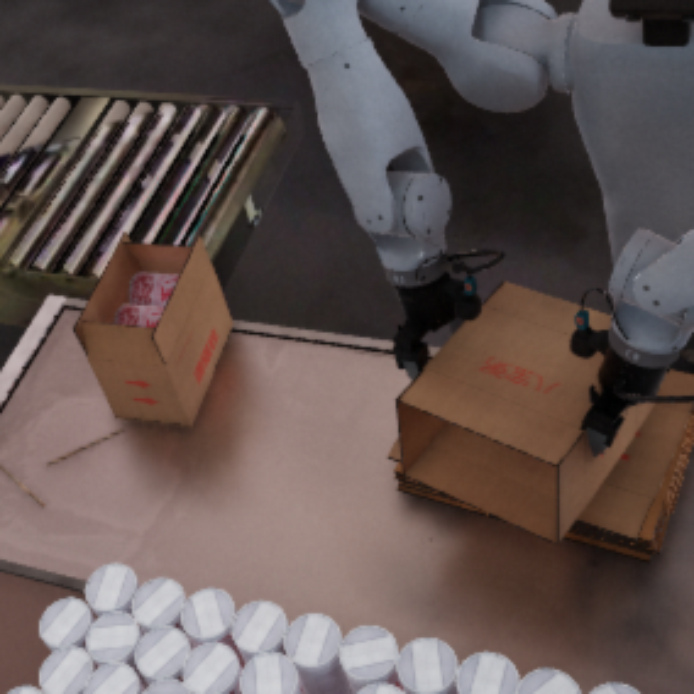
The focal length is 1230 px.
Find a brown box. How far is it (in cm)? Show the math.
Location: (174, 382)
Edges: (116, 417), (187, 244)
Span in the image = sqrt((187 - 116)^2 + (417 - 244)^2) = 187 px
True span ≈ 28.7 cm
Distance = focal length * true span / span in the image = 1230 * 28.7 / 187 = 188.8 cm
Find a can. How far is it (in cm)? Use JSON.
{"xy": [76, 619], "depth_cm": 148.8}
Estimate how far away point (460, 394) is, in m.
1.458
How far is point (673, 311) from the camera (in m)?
1.236
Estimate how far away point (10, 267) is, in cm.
243.3
